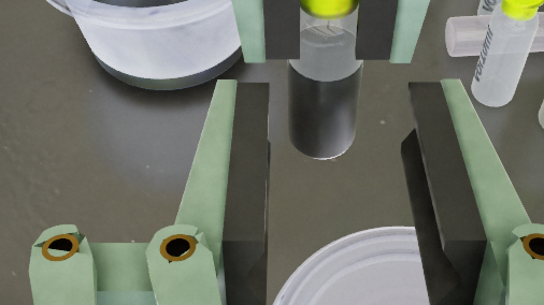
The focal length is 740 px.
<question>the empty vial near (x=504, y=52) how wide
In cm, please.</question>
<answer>around 1.7 cm</answer>
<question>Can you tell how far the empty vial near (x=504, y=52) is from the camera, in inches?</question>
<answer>around 11.4 in</answer>
